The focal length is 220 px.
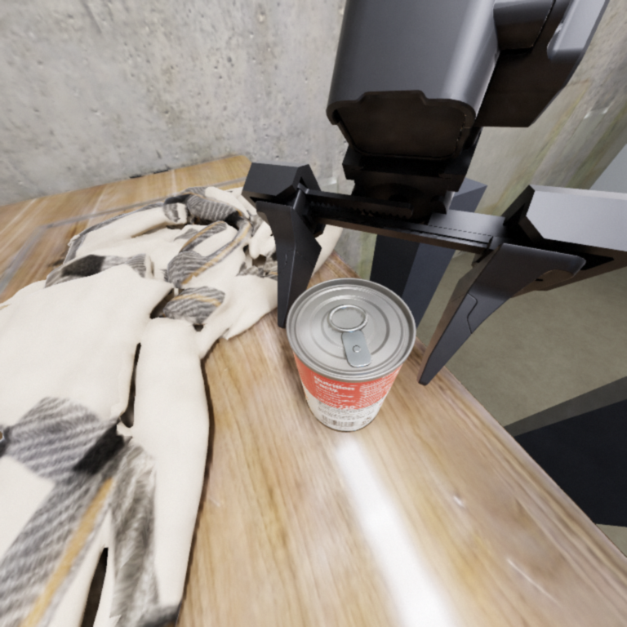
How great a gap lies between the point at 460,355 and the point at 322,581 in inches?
49.91

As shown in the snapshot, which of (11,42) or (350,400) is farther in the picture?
(11,42)

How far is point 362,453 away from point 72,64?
0.906 m

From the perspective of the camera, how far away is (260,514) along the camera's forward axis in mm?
145

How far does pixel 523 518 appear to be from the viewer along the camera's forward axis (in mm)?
135

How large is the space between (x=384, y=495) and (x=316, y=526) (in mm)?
48

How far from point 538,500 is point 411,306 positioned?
564 mm

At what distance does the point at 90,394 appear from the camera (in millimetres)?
153

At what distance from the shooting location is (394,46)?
0.061m

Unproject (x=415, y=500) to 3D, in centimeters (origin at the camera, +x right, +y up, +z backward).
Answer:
(6.7, -12.3, -14.4)

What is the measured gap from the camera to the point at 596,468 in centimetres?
32.7

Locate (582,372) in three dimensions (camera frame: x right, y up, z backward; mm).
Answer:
(1275, -281, -1037)

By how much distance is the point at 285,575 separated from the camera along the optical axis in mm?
127

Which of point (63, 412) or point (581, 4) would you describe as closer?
point (581, 4)

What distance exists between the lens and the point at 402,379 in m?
0.196

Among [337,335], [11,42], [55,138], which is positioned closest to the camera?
[337,335]

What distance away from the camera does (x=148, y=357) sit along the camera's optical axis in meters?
0.189
